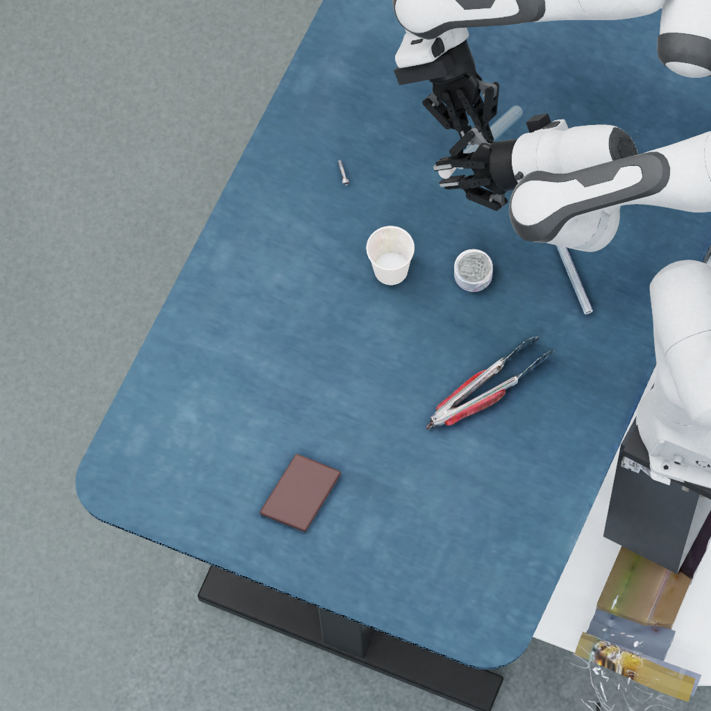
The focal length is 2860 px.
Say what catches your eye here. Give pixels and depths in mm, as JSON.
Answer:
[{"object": "thin grey tube", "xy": [582, 300], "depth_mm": 4480}, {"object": "white paper cup", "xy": [395, 243], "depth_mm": 4497}, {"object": "clear test tube", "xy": [503, 127], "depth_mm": 4425}, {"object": "small white jar", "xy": [469, 263], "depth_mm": 4487}]

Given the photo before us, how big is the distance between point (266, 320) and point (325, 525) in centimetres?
35.1

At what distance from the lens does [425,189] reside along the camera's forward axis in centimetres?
457.0

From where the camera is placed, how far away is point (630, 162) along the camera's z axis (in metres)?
3.944

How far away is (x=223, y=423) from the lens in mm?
4437

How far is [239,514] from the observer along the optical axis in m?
4.383

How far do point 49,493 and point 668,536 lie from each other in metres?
1.183

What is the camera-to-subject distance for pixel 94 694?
5.049 m

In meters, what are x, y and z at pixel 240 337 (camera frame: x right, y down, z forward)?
(-0.181, -0.028, 4.487)

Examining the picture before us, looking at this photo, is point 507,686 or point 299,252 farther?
point 507,686

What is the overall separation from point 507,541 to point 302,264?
0.559m

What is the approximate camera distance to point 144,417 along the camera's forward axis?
4443 millimetres

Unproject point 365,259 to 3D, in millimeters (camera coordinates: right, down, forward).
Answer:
(16, -153, 4529)

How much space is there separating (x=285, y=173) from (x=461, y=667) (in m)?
0.992

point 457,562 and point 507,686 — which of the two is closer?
point 457,562

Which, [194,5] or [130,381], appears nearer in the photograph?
[130,381]

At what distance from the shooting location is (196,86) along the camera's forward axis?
5.471 meters

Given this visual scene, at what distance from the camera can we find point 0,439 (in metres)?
5.224
